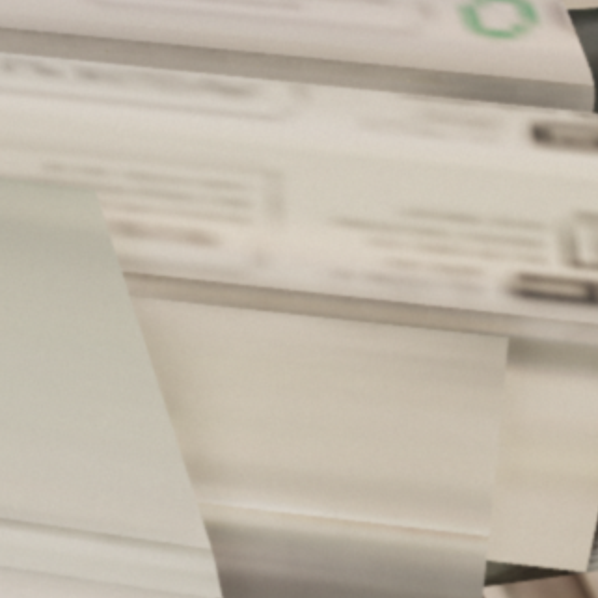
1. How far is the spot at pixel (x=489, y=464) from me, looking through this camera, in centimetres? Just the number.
22.1
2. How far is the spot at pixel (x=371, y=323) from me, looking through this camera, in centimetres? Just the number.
23.6
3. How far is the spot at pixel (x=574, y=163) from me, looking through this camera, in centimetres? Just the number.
25.0
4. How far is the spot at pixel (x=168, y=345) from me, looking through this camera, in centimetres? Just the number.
23.5
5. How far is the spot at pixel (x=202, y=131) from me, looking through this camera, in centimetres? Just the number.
25.7
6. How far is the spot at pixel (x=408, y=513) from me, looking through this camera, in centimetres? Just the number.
21.7
